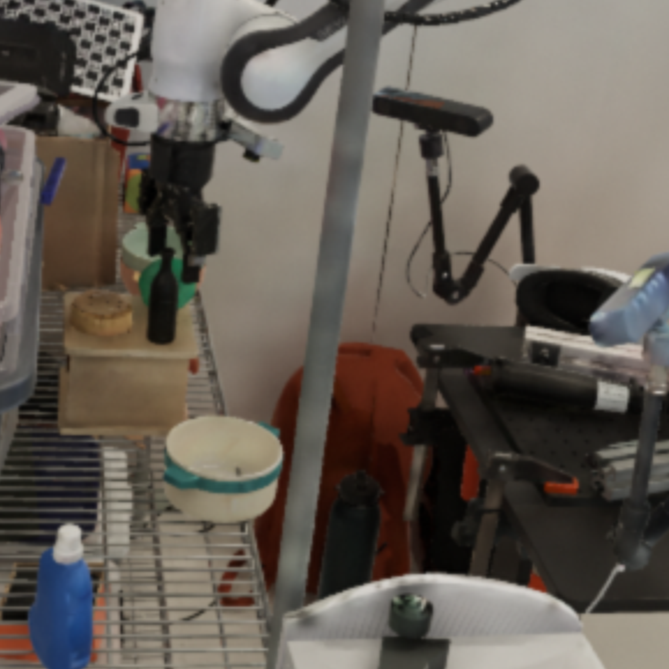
[request] The point at (570, 322): how much farther than the white pot at pixel (204, 450)? Answer in centimeters. Spell it out.
[reply] thirty-four centimetres
[request] More than 200 centimetres between the camera and the point at (512, 373)?
[reply] no
[request] Which is the closer of the two, the point at (216, 17) or the point at (366, 387)?
[reply] the point at (216, 17)
[request] Estimate depth: the point at (142, 322). Answer in centimeters. Spell it out.
[reply] one hundred fifty-eight centimetres
[request] What's the camera's distance to the point at (355, 100)? Answer in centimeters. Spell it out.
[reply] ninety-four centimetres
[request] Camera distance of the point at (364, 89)? Answer in centimeters. Spell it out.
[reply] ninety-four centimetres
[request] Give me the direct distance from the white pot at pixel (204, 450) to the point at (366, 387). Answer in centimeters. Spell it out.
[reply] ninety-seven centimetres
